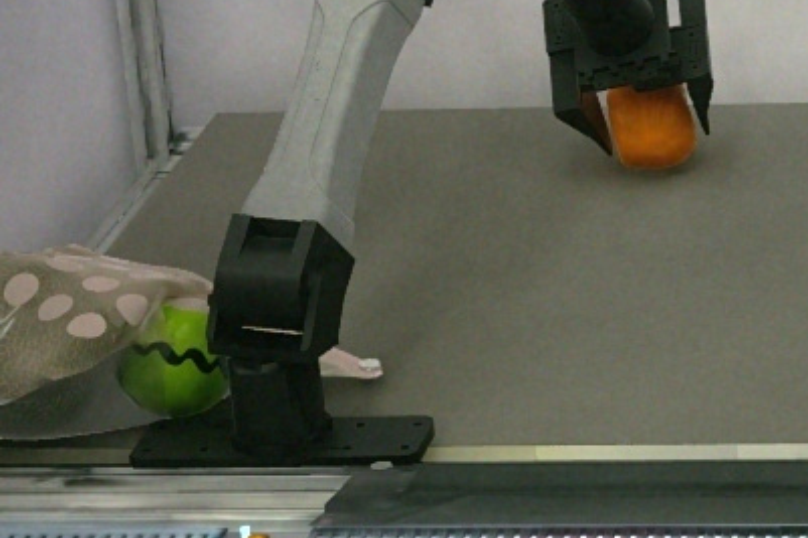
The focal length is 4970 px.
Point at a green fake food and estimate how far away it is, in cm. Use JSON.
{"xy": [182, 377], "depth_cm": 339.8}
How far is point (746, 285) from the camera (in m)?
3.61
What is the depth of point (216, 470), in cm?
334.7
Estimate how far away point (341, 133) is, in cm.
337.0
